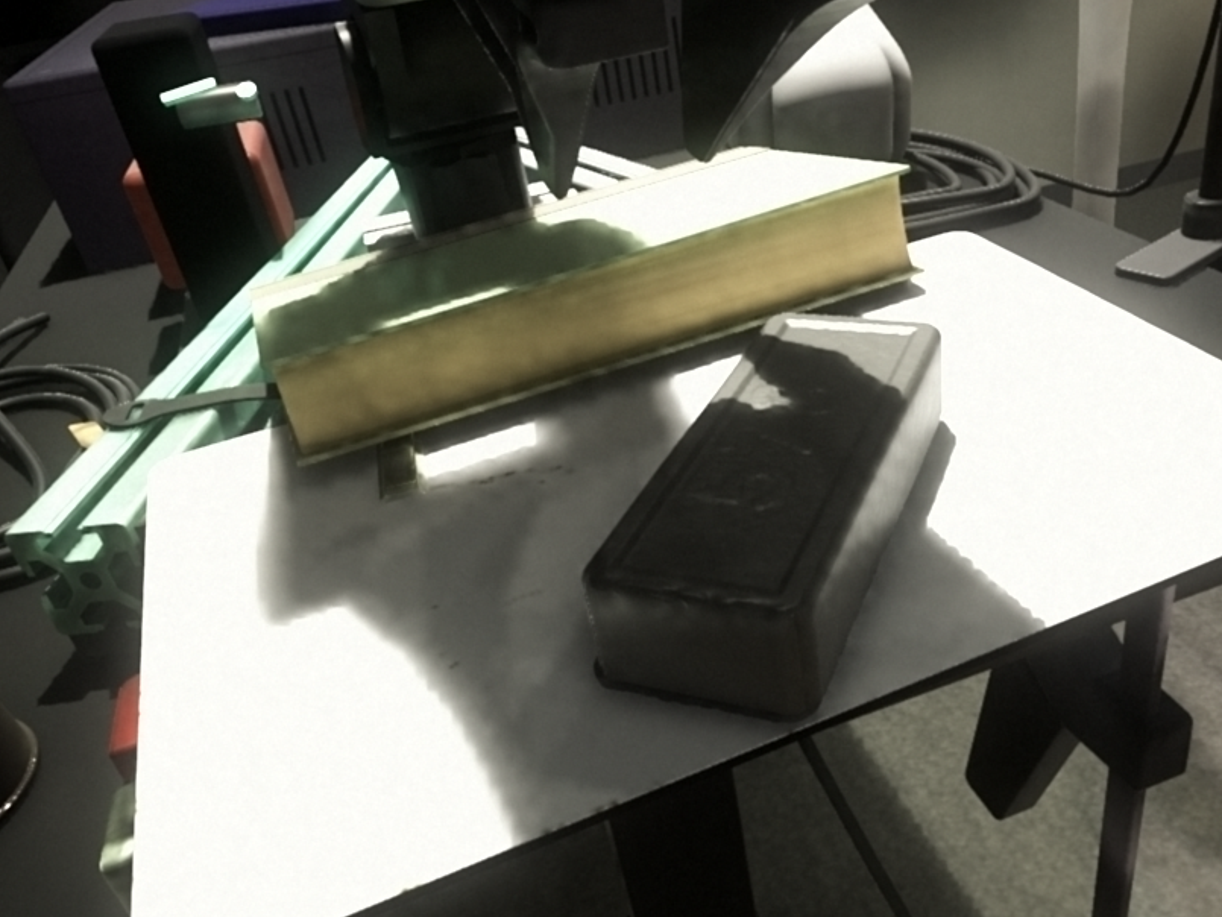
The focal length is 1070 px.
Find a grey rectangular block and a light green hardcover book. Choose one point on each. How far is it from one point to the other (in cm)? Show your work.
Grey rectangular block: at (738, 560), depth ≈ 21.7 cm
Light green hardcover book: at (550, 299), depth ≈ 33.0 cm
Offset across the image ≈ 9.4 cm
Depth offset = 33.0 − 21.7 = 11.3 cm
Straight-line distance = √(offset across the image² + depth offset²) = √(9.4² + 11.3²) = 14.7 cm
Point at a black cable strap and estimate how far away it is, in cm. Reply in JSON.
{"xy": [228, 393], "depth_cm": 38.7}
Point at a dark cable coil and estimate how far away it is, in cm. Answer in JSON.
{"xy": [919, 219], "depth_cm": 57.6}
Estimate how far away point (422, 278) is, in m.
0.361
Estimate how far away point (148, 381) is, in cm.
54.4
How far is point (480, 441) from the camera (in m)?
0.324
